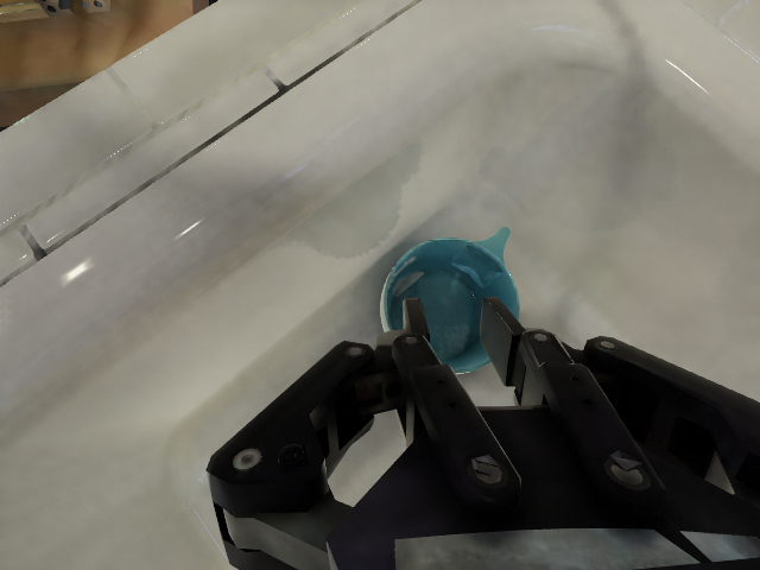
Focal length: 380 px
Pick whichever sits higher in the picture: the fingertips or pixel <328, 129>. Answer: pixel <328, 129>
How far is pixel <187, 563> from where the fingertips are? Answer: 9.6in
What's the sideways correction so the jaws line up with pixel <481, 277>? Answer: right by 2.1in
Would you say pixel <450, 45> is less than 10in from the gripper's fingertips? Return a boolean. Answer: true
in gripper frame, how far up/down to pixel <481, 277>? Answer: down by 1.2in
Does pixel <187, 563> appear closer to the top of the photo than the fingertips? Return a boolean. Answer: false
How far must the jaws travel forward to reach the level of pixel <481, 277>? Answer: 5.5in
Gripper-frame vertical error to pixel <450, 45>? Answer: up by 4.4in
